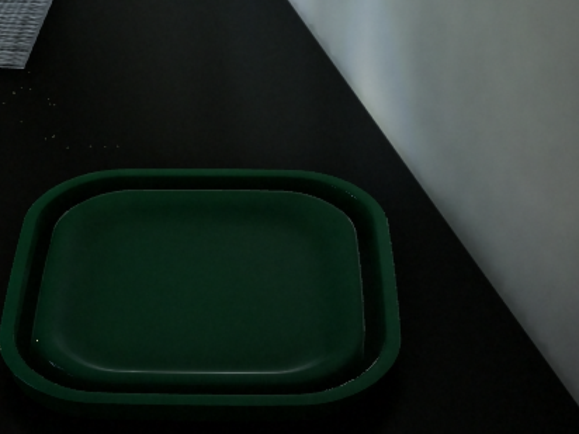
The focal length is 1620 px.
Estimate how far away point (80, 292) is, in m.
0.384
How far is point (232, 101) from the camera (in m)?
0.465
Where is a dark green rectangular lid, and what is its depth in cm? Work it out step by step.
Location: (108, 332)
Opposite edges: (7, 294), (397, 294)
Apparent size = 397 - 7 = 390 px
True size ≈ 9.1 cm
Distance from the camera = focal length * true size / apparent size = 1620 * 9.1 / 390 = 37.8 cm
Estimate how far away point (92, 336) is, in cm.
37.1
